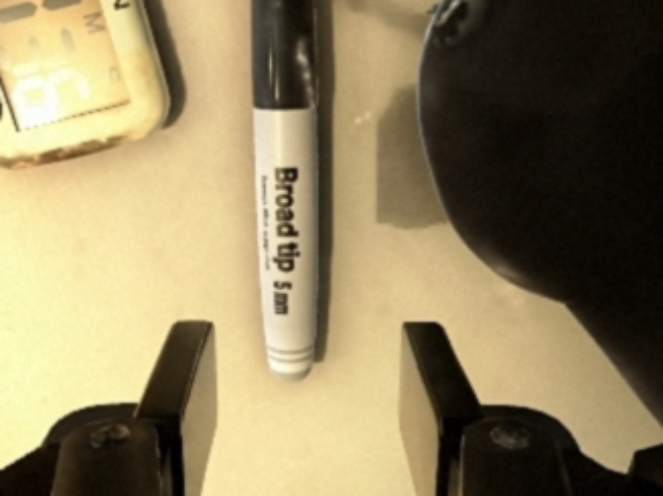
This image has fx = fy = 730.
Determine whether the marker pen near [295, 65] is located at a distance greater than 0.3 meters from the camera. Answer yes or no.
no
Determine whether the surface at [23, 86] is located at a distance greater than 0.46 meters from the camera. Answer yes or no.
no
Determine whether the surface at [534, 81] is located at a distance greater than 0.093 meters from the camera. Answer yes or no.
yes
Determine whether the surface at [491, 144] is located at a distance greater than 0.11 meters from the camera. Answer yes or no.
yes
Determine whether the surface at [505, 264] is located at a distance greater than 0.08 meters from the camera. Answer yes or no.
yes
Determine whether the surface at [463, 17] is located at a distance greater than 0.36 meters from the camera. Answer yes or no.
no
